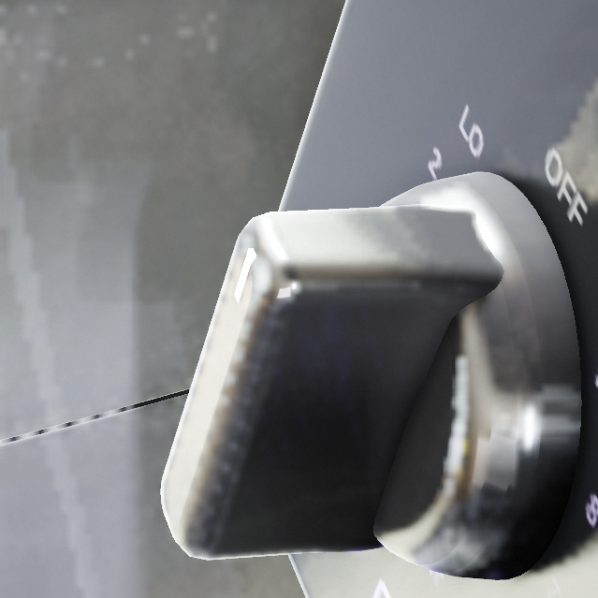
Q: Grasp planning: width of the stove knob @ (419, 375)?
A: My estimate is 1.8 inches.
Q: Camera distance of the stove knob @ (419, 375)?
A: I'd estimate 16.5 inches.
